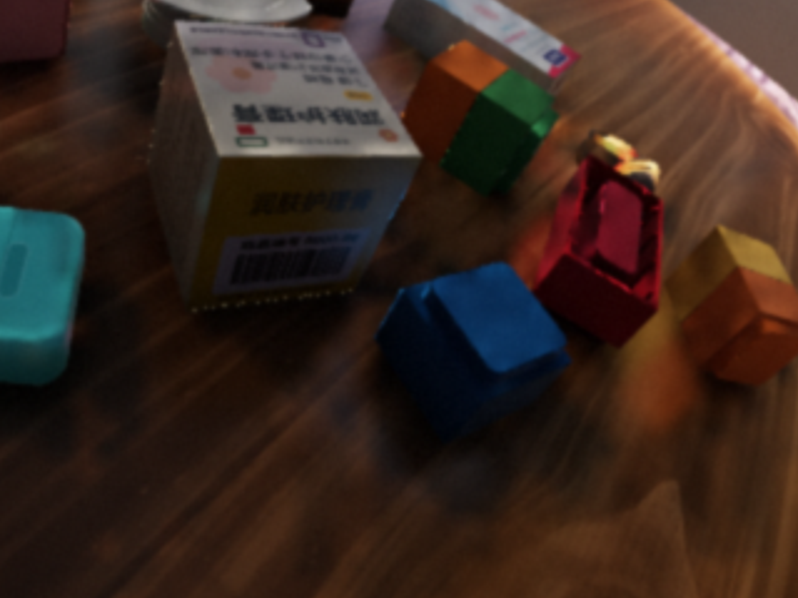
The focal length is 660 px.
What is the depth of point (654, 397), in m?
0.19
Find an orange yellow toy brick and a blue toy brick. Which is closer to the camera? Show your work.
Orange yellow toy brick: pixel (766, 320), depth ≈ 18.7 cm
Blue toy brick: pixel (482, 325), depth ≈ 14.1 cm
Compare the depths: 14.1 < 18.7
Answer: blue toy brick
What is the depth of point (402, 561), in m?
0.12
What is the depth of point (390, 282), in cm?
17.2
